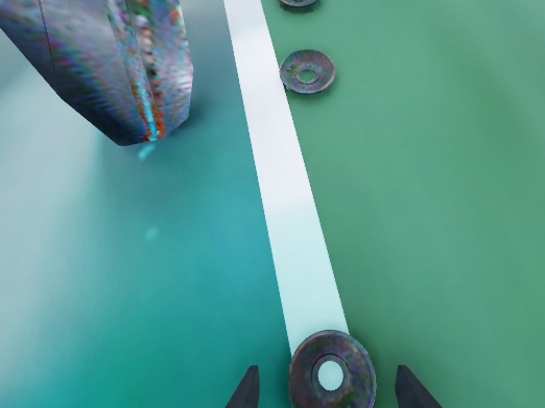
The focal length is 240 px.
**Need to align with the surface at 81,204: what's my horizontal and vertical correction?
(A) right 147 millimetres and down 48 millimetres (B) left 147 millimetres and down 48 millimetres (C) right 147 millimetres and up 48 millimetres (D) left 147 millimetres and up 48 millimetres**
(D) left 147 millimetres and up 48 millimetres

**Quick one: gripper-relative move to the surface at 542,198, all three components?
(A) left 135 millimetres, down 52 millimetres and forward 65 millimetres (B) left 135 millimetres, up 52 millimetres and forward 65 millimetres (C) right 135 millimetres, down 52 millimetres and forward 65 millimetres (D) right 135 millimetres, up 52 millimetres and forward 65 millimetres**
(D) right 135 millimetres, up 52 millimetres and forward 65 millimetres

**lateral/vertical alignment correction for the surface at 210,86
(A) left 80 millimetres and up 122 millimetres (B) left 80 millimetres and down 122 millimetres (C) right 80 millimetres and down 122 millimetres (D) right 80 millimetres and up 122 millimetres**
(A) left 80 millimetres and up 122 millimetres

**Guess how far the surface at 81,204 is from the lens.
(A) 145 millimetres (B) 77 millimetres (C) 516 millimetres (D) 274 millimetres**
(A) 145 millimetres

